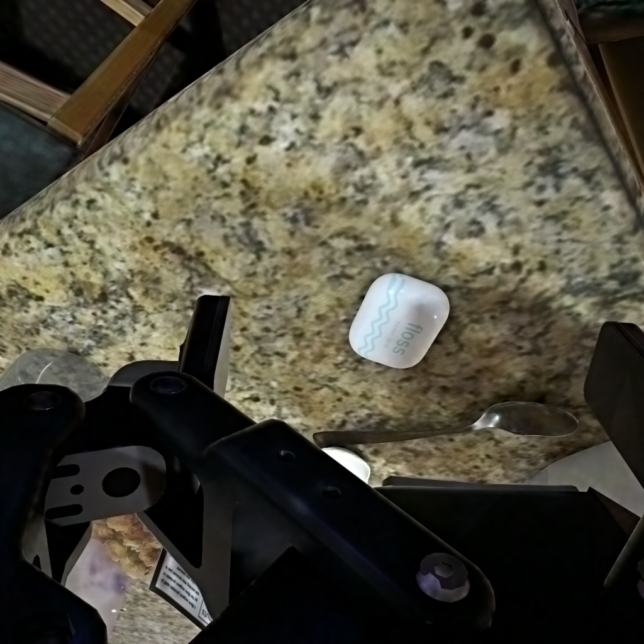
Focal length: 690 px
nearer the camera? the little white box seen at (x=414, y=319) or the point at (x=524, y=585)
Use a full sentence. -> In the depth comparison of the little white box seen at (x=414, y=319) and the point at (x=524, y=585), the closer one is the point at (x=524, y=585).
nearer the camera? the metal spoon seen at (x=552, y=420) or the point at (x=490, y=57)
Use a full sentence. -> In the depth comparison of the metal spoon seen at (x=552, y=420) and the point at (x=490, y=57), the closer one is the point at (x=490, y=57).
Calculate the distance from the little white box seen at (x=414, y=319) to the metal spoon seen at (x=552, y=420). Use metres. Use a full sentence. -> The little white box seen at (x=414, y=319) and the metal spoon seen at (x=552, y=420) are 0.124 m apart.
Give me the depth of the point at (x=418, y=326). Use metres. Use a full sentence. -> The z-distance from the camera to the point at (x=418, y=326) is 0.363 m.
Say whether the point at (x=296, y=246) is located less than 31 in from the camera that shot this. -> yes
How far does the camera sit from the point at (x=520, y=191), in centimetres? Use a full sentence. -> The camera sees the point at (x=520, y=191) at a depth of 32.4 cm.
